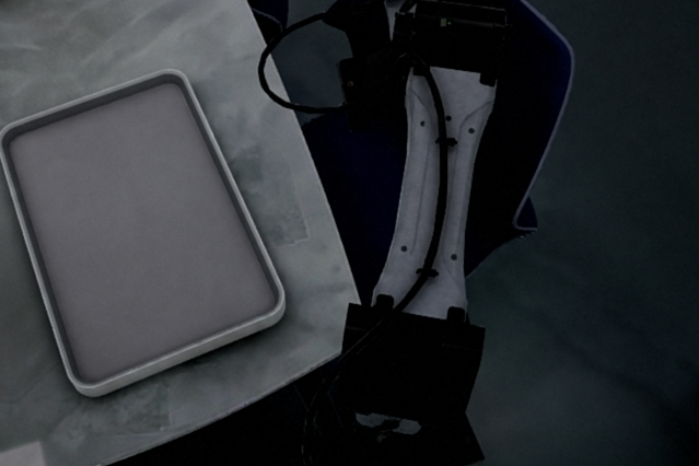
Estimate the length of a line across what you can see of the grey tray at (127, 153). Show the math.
Physical span ≈ 26.8 cm
Opposite edges: (33, 268), (237, 187)
Span in pixels = √((237 − 33)² + (268 − 187)²) = 219 px
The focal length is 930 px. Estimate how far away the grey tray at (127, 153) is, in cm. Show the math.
Depth = focal length × physical span / span in pixels = 930 × 26.8 / 219 = 113.8 cm
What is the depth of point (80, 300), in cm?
112.2
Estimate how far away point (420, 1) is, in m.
0.692
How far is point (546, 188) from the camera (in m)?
2.024
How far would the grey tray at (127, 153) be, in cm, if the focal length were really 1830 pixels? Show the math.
Depth = focal length × physical span / span in pixels = 1830 × 26.8 / 219 = 223.9 cm
